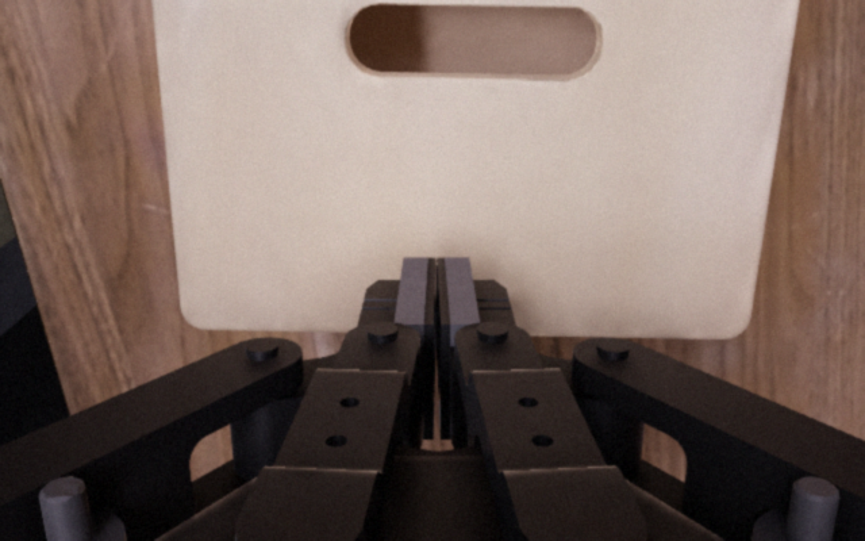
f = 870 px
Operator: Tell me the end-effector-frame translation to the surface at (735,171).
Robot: right: 7.3 centimetres, up: 1.9 centimetres, forward: 4.5 centimetres
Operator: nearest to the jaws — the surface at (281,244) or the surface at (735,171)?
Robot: the surface at (281,244)
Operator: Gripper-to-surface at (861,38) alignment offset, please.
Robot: right: 15.2 centimetres, up: 3.9 centimetres
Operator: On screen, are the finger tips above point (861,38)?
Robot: no
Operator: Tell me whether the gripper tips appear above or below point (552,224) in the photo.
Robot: below
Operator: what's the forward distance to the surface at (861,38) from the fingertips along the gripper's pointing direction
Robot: 15.5 centimetres
